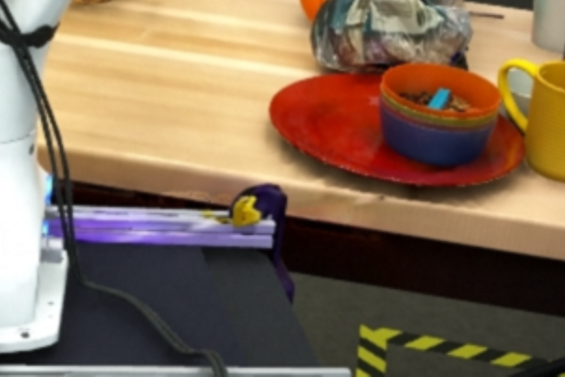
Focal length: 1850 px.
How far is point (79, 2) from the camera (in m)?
2.219
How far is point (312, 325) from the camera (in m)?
3.482
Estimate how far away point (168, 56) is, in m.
2.098
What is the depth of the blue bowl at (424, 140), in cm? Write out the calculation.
True size ≈ 10.6 cm
Edges: (380, 127), (486, 145)
Size in pixels = √((486 - 380)² + (145 - 127)²) = 108 px
Distance from the camera = focal length · true size / size in pixels = 1850 · 10.6 / 108 = 181.6 cm
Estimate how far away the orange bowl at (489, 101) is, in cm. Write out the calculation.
True size ≈ 11.9 cm
Edges: (382, 81), (499, 100)
Size in pixels = √((499 - 382)² + (100 - 81)²) = 119 px
Distance from the camera = focal length · true size / size in pixels = 1850 · 11.9 / 119 = 185.0 cm
